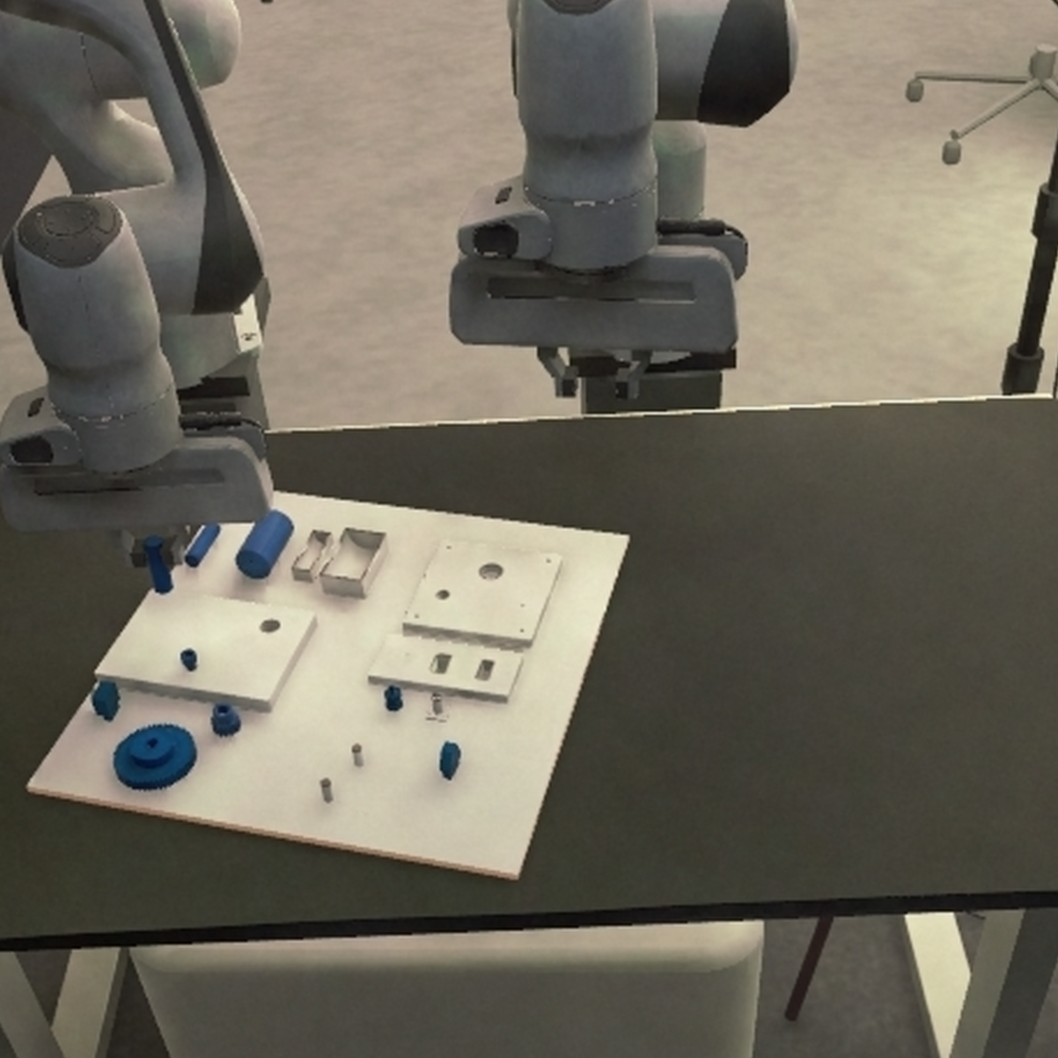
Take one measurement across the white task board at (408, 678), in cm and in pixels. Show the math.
Actual size: about 38.0 cm
Edges: (125, 628), (573, 708)
Size in pixels = sqrt((573 - 125)^2 + (708 - 628)^2) = 455 px
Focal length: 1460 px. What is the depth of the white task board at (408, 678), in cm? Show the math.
Distance = focal length * actual size / size in pixels = 1460 * 38.0 / 455 = 121.9 cm
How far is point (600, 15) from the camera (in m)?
0.853
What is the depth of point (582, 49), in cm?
86.1
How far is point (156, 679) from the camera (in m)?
1.166
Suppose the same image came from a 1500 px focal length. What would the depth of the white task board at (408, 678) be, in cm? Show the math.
Distance = focal length * actual size / size in pixels = 1500 * 38.0 / 455 = 125.3 cm
